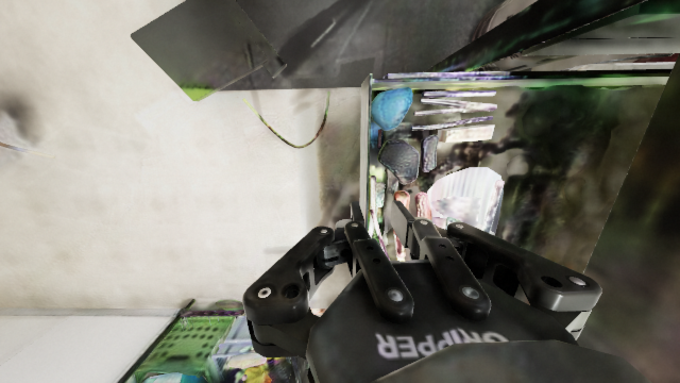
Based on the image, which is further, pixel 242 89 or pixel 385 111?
pixel 242 89

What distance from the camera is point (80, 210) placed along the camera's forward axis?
3.369 feet

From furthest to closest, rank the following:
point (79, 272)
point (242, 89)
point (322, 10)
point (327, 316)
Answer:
point (79, 272) → point (242, 89) → point (322, 10) → point (327, 316)

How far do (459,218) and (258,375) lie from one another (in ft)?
3.851

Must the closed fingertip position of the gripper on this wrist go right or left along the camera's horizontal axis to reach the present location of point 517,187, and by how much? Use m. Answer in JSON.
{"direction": "right", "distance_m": 0.200}

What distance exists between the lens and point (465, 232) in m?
0.111

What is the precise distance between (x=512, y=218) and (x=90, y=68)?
1.474 metres

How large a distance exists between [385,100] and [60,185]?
1612 millimetres

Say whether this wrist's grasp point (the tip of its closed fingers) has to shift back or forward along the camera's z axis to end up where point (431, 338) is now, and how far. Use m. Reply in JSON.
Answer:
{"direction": "back", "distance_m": 0.108}

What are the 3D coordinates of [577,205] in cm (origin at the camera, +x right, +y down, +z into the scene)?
(32.2, 1.9, 27.5)

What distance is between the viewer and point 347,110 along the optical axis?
0.890 meters

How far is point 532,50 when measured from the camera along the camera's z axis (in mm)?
207

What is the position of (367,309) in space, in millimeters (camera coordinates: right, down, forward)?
(9, 41, 71)

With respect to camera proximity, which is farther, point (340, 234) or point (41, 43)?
point (41, 43)

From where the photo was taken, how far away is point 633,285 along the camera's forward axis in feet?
0.399

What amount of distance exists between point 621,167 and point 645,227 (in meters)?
0.230

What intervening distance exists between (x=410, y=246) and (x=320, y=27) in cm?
94.9

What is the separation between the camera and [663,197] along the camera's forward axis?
4.31 inches

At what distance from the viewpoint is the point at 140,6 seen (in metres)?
0.767

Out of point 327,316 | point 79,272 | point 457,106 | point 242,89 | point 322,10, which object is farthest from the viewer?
point 79,272

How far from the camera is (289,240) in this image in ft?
3.599

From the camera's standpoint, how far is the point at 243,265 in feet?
3.754

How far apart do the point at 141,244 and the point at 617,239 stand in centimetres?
159.6

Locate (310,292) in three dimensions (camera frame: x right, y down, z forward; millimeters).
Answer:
(-15, 51, 102)

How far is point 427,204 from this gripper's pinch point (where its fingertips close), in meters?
0.073

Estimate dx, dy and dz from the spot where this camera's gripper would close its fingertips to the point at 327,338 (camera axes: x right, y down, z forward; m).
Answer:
(-0.033, 0.028, -0.108)

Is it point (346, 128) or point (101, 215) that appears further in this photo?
point (101, 215)
